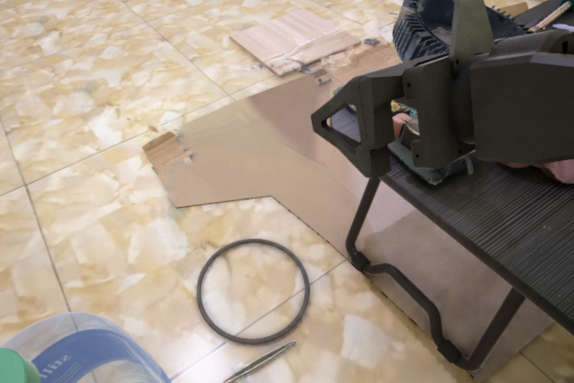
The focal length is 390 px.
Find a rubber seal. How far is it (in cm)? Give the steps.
Position in the image: (207, 264)
Edges: (196, 291), (309, 291)
Size in pixels = 309 − 196 = 113 px
True size ≈ 17.5 cm
Depth = focal length × true size ÷ size in pixels = 390 × 17.5 ÷ 113 = 60.4 cm
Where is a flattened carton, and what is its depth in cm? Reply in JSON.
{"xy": [283, 47], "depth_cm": 108.2}
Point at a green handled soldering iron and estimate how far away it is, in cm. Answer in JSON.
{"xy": [566, 5], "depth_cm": 61.0}
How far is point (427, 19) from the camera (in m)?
0.541
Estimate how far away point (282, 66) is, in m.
1.020
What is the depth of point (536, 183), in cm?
39.9
